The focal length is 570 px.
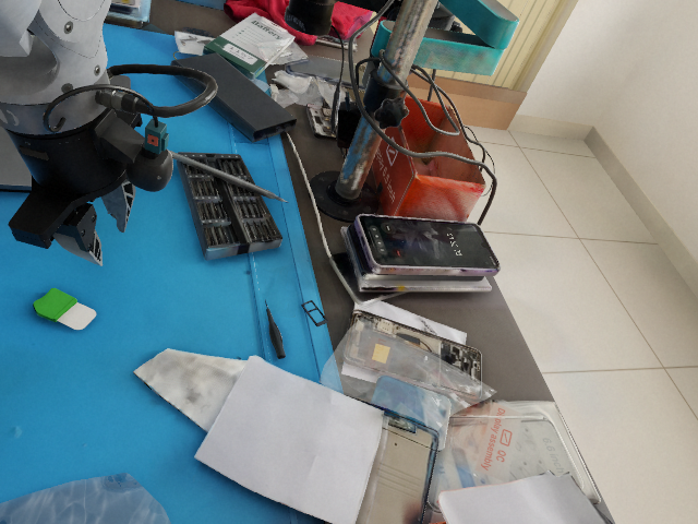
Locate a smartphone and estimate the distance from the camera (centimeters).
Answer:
(435, 249), 64.2 centimeters

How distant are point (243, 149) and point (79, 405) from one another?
0.392 metres

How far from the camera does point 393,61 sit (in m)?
0.585

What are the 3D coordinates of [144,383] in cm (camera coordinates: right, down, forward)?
(-16.8, 10.0, 47.3)

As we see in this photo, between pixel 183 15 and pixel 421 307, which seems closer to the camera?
pixel 421 307

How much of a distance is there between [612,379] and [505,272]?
48.8cm

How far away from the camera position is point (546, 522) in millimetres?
445

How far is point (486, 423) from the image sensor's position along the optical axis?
0.544m

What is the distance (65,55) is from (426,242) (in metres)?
0.418

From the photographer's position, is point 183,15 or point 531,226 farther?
point 531,226

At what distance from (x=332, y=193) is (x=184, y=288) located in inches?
9.30

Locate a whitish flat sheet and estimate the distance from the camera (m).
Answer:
(200, 401), 0.472 m

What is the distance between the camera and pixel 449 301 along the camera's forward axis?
652 millimetres

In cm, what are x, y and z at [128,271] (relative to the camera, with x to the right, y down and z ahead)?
(-21.0, 0.9, 54.7)

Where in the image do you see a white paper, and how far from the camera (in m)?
[284, 442], 0.463 m

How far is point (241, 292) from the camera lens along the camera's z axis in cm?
57.0

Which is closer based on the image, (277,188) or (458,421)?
(458,421)

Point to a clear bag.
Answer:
(399, 373)

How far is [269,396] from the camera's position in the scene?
49.0 cm

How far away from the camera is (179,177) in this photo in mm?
660

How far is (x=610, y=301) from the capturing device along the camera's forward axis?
6.733 ft

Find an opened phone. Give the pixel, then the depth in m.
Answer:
[471,355], 0.595 m
